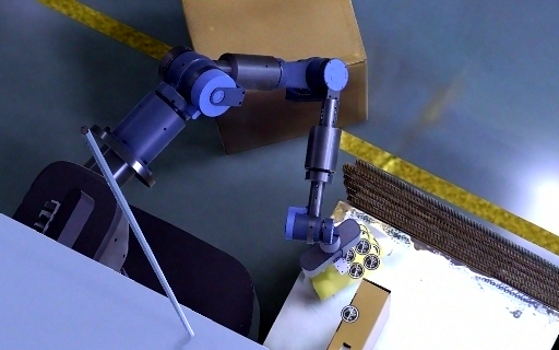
From where the picture was taken, the flat carton seen at (507, 275) is about 15 feet away.
From where the picture was taken, the brown cardboard box seen at (375, 302) is about 14 feet away.
From where the picture was taken, the spot at pixel (80, 69) is about 18 feet away.
From where the picture was taken, the spot at pixel (339, 319) is about 15 feet away.
From where the picture was taken, the spot at pixel (367, 195) is about 15 feet away.
